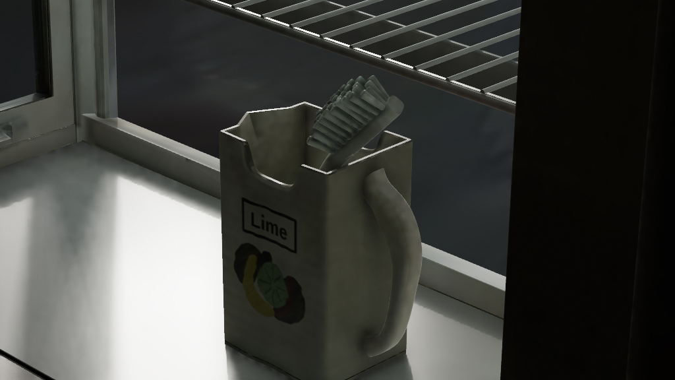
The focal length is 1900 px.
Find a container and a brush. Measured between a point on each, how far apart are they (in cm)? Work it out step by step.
Container: at (328, 307), depth ≈ 137.1 cm
Brush: at (337, 136), depth ≈ 132.0 cm
Offset across the image ≈ 12.1 cm
Depth offset = 137.1 - 132.0 = 5.1 cm
Distance = √(offset across the image² + depth offset²) = √(12.1² + 5.1²) = 13.1 cm
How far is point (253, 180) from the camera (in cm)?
138.1
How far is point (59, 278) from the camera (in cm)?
156.8
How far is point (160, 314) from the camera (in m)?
1.51
